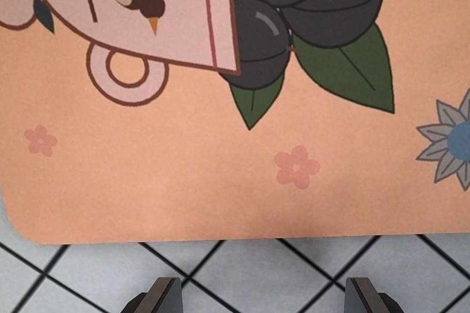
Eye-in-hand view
<question>In the direction the gripper is pointing, how far off is the spot at (183, 217)? (Unit: inches)</question>
<answer>0.5 inches</answer>
<question>Which direction, left or right, aligns the end effector with the spot at (183, 217)?
A. left
B. right</question>
<answer>A</answer>
